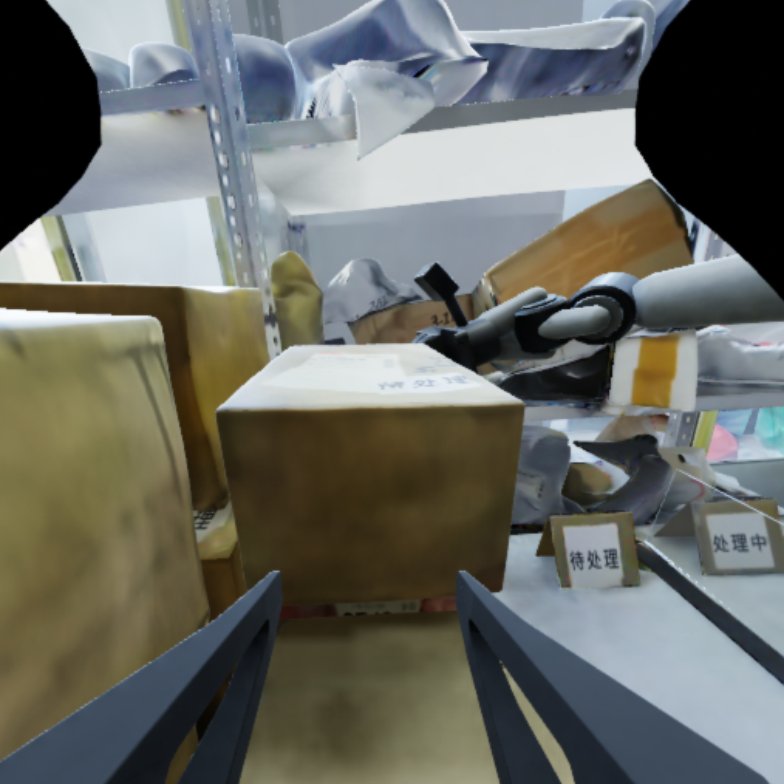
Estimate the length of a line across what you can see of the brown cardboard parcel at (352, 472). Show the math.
True size ≈ 13.7 cm
Opposite edges: (225, 478), (517, 466)
Apparent size = √((517 - 225)² + (478 - 466)²) = 292 px
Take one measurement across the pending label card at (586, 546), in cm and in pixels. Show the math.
True size ≈ 9.8 cm
Opposite edges: (585, 511), (588, 588)
Apparent size = √((588 - 585)² + (588 - 511)²) = 77 px
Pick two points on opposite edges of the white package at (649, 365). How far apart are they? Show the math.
True size ≈ 10.5 cm
Opposite edges: (649, 335), (649, 406)
Apparent size = 406 - 335 = 71 px
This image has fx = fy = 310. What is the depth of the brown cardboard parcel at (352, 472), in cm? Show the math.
Distance from the camera = focal length × true size / apparent size = 310 × 13.7 / 292 = 14.5 cm
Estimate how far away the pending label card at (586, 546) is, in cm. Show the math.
Distance from the camera = focal length × true size / apparent size = 310 × 9.8 / 77 = 39.5 cm
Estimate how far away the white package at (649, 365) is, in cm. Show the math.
Distance from the camera = focal length × true size / apparent size = 310 × 10.5 / 71 = 45.8 cm
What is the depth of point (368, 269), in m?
0.53
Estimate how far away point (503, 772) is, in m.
0.08
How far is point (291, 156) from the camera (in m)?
0.44
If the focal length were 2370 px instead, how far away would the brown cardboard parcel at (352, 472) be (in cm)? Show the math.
Distance from the camera = focal length × true size / apparent size = 2370 × 13.7 / 292 = 111.2 cm
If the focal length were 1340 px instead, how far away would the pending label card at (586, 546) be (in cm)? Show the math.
Distance from the camera = focal length × true size / apparent size = 1340 × 9.8 / 77 = 170.5 cm
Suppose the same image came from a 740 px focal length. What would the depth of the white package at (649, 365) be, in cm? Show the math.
Distance from the camera = focal length × true size / apparent size = 740 × 10.5 / 71 = 109.4 cm
